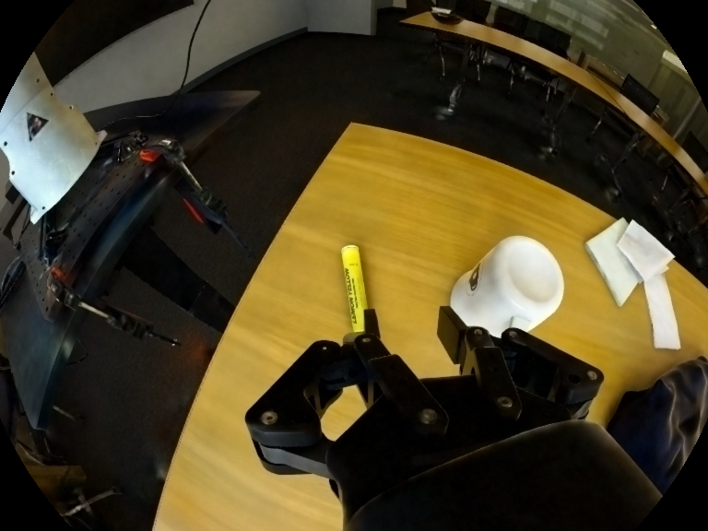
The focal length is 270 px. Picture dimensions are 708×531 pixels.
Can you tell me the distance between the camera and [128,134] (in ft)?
0.89

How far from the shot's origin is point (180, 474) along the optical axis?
6.83 inches

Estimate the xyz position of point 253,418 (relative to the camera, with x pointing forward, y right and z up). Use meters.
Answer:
(0.069, -0.031, -0.047)

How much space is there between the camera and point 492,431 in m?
0.06

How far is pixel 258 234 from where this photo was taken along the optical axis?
1.20 meters

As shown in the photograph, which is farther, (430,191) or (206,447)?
(430,191)

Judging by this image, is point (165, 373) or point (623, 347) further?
point (165, 373)

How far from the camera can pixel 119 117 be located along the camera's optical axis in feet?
1.34

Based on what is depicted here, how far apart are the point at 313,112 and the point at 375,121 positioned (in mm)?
470

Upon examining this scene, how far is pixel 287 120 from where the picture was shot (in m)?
1.69

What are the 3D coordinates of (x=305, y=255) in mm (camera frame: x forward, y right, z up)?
(295, -54, 11)

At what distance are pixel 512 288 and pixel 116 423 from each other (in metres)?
1.54

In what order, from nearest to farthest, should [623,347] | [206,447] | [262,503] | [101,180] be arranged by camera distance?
1. [262,503]
2. [206,447]
3. [623,347]
4. [101,180]

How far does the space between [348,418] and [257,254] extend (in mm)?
1048

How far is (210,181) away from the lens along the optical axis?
1404mm

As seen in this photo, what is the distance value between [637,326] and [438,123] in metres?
1.82

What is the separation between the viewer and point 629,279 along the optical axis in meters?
0.27

